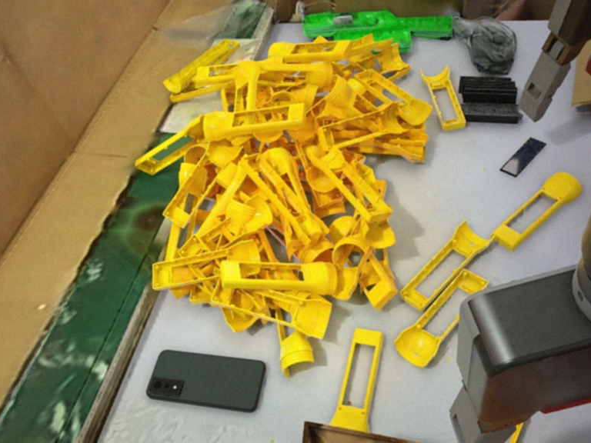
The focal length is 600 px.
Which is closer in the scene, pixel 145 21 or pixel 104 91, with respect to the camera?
pixel 104 91

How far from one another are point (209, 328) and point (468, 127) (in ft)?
1.91

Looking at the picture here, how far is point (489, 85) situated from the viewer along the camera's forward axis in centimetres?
111.8

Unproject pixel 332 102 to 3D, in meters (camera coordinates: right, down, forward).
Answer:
(0.060, -0.192, 0.981)

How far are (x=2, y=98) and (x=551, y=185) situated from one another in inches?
34.76

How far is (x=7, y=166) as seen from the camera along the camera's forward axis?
0.97 meters

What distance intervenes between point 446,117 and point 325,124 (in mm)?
235

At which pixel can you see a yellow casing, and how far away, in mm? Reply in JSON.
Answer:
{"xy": [318, 271], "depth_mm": 856}

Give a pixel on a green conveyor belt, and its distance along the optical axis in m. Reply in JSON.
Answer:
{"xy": [51, 374], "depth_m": 0.820}

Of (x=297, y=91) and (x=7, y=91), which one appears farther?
(x=297, y=91)

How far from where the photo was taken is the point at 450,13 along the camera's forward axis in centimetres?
131.4

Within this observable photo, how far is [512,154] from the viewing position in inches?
40.86

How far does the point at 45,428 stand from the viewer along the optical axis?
2.521 ft

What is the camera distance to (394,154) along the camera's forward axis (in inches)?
40.96

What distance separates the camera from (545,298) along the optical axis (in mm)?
298

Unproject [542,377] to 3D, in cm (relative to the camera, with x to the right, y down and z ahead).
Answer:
(12.5, 7.9, 31.2)

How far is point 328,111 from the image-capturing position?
1.03 metres

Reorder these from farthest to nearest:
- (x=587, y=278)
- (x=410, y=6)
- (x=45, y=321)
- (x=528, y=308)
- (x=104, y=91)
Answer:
(x=410, y=6) → (x=104, y=91) → (x=45, y=321) → (x=528, y=308) → (x=587, y=278)

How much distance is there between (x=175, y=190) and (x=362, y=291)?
364mm
